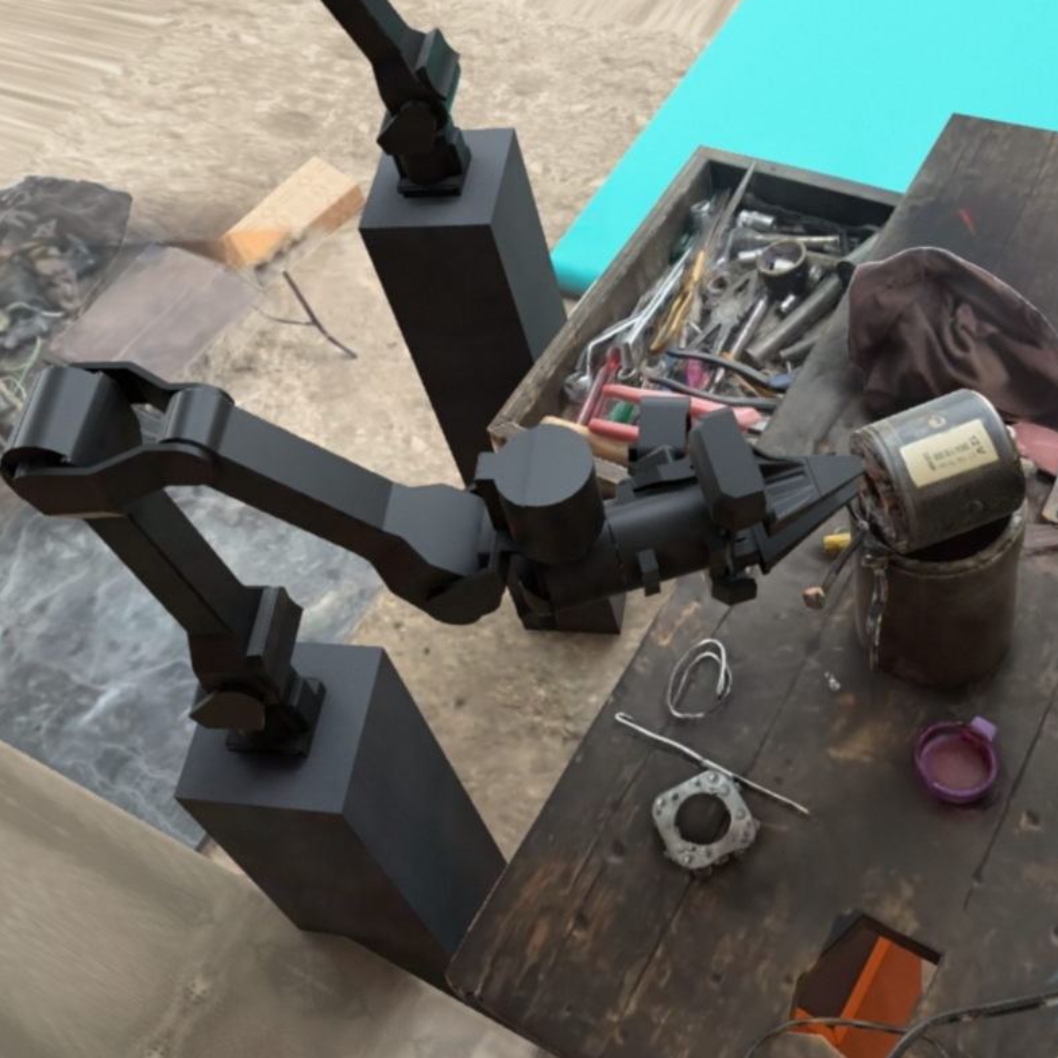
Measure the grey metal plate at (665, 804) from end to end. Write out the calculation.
Physical size ≈ 6.2 cm
Endpoints: (665, 843), (746, 804)
Size in the image = √((746 − 665)² + (843 − 804)²) = 90 px
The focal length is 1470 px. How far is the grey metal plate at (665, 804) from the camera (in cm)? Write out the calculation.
Depth = focal length × physical size ÷ size in the image = 1470 × 6.2 ÷ 90 = 101.3 cm
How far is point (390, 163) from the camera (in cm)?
153.7
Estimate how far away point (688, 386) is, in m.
1.32
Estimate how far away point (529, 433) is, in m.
0.84
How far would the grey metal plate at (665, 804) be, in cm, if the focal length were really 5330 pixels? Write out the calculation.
Depth = focal length × physical size ÷ size in the image = 5330 × 6.2 ÷ 90 = 367.2 cm
